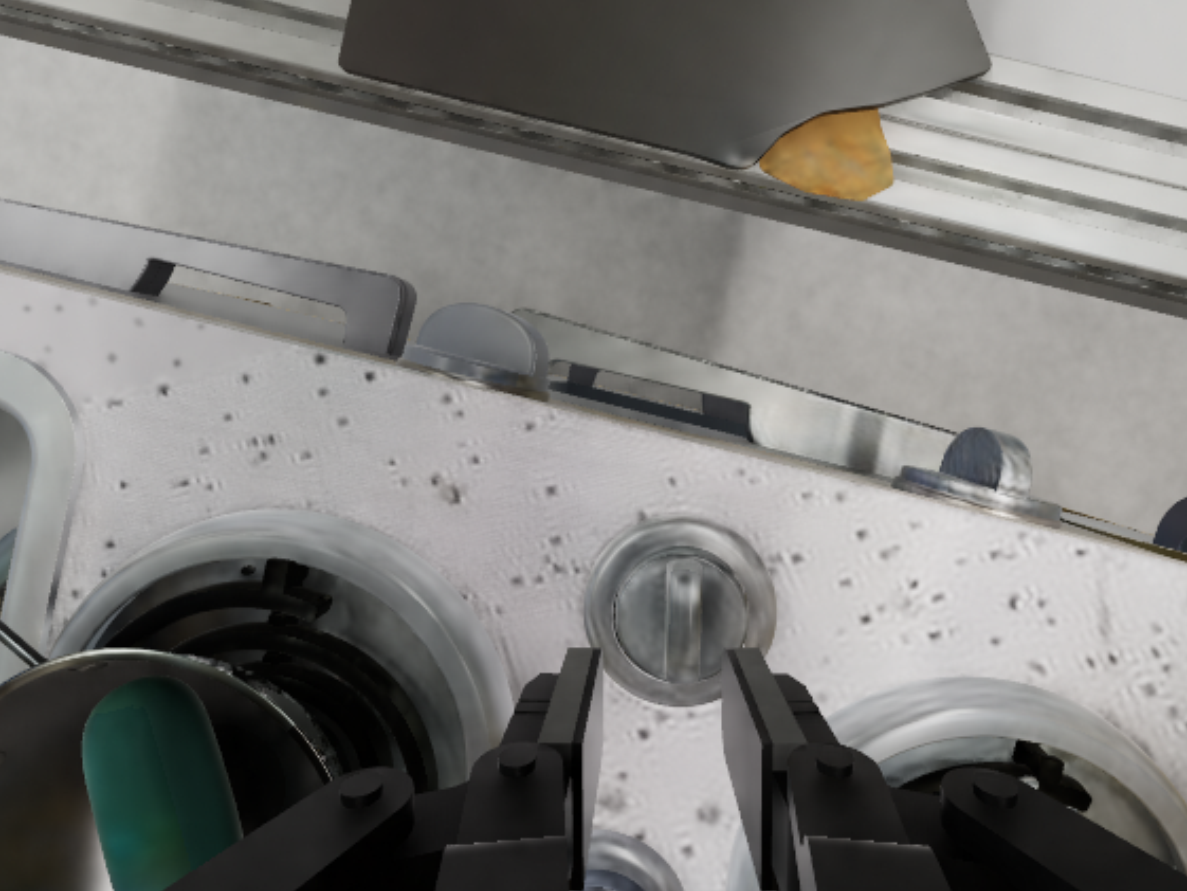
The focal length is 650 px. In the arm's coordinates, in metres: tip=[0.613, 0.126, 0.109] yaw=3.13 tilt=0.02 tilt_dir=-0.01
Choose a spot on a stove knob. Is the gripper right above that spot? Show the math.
Stove knob: pixel (680, 589)
Spot straight below the gripper: (660, 617)
Error right in the picture ≈ 0.005 m
Error up in the picture ≈ 0.010 m
Picture right, in the arm's axes = (cos(yaw), sin(yaw)) = (cos(3.13), sin(3.13)) = (-1.000, 0.012)
Picture up, in the arm's axes = (-sin(yaw), cos(yaw)) = (-0.012, -1.000)
Move = error right · picture right + error up · picture up = 0.005 · (-1.000, 0.012) + 0.010 · (-0.012, -1.000) = (-0.005, -0.010) m
Target = tip + move = (0.613, 0.126) + (-0.005, -0.010) = (0.608, 0.116) m
Distance to move = √((-0.005)² + (-0.010)²) = 0.011 m
Lined up (within 0.02 m)? 0.011 < 0.02, so yes
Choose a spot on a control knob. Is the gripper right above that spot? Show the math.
Control knob: pixel (978, 479)
Spot straight below the gripper: (660, 617)
Error right in the picture ≈ 0.114 m
Error up in the picture ≈ 0.028 m
Picture right, in the arm's axes = (cos(yaw), sin(yaw)) = (cos(3.13), sin(3.13)) = (-1.000, 0.012)
Picture up, in the arm's axes = (-sin(yaw), cos(yaw)) = (-0.012, -1.000)
Move = error right · picture right + error up · picture up = 0.114 · (-1.000, 0.012) + 0.028 · (-0.012, -1.000) = (-0.114, -0.027) m
Target = tip + move = (0.613, 0.126) + (-0.114, -0.027) = (0.499, 0.099) m
Distance to move = √((-0.114)² + (-0.027)²) = 0.117 m
Lined up (within 0.02 m)? 0.117 ≥ 0.02, so no
